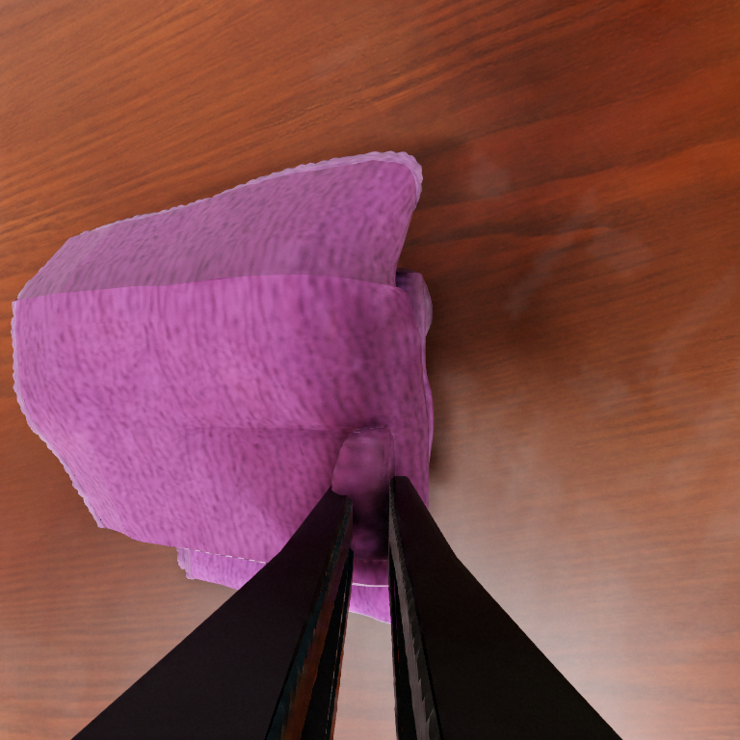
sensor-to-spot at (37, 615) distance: 208 mm.
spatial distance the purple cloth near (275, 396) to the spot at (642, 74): 176 mm.
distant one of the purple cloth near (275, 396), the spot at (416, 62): The spot at (416, 62).
